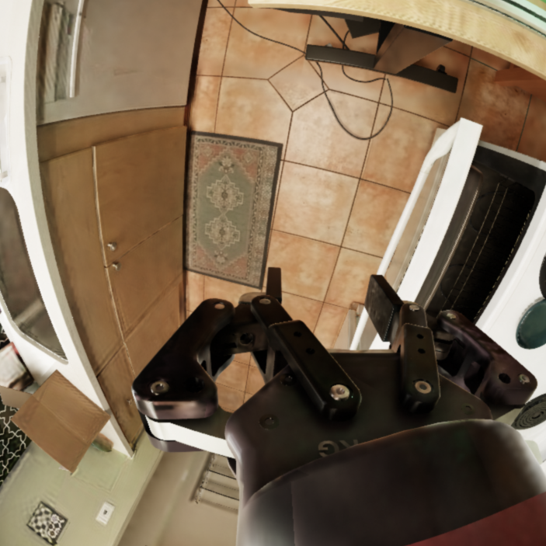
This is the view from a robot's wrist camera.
- What is the depth value of the oven door at pixel (455,193)? (Unit: inches)
- 18.3 inches
- What is the depth value of the mat at pixel (244,179)? (Unit: inches)
- 54.5 inches
- What is the depth value of the small dark teal dish at pixel (538,332)? (Unit: inches)
- 18.4 inches
- What is the depth value of the cabinet door at pixel (144,161)? (Unit: inches)
- 39.2 inches
- What is the depth value of the brown cardboard box at pixel (50,422)? (Unit: inches)
- 34.0 inches
- What is the depth value of the point at (335,312)? (Unit: inches)
- 65.4 inches
- How far is it from the oven door at pixel (455,193) over to the mat at pixel (244,179)? (Unit: inches)
- 42.3 inches
